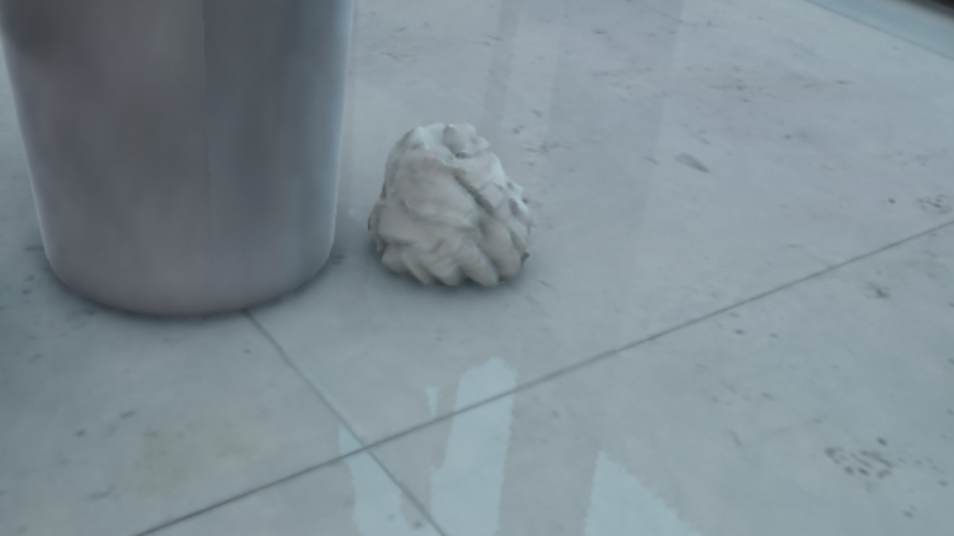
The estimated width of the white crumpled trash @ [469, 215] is 9.2 centimetres.
